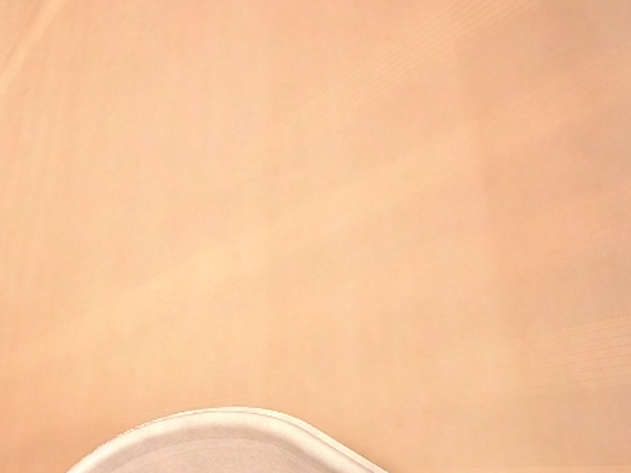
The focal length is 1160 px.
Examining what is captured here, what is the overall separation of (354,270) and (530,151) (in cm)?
5.3

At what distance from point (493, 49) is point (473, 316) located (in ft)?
0.28

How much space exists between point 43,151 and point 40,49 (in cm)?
5.3

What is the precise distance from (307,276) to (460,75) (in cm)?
7.2

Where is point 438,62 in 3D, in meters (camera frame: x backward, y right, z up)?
(-0.334, 0.034, 0.049)

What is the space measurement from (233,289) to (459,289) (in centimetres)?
6.2

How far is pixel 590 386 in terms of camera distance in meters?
0.26

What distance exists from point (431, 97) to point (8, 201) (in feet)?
0.46

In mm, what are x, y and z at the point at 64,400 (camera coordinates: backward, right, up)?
(-309, -68, -45)

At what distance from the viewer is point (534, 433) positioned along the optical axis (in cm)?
25.8

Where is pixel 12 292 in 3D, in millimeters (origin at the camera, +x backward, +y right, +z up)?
(-341, -91, -17)

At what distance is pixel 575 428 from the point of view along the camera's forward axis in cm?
25.5

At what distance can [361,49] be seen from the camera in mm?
349

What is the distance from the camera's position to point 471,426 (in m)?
0.26

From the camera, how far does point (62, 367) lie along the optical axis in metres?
0.32

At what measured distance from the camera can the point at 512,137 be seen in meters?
0.31

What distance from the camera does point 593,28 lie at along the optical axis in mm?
321

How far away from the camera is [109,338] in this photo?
1.039ft
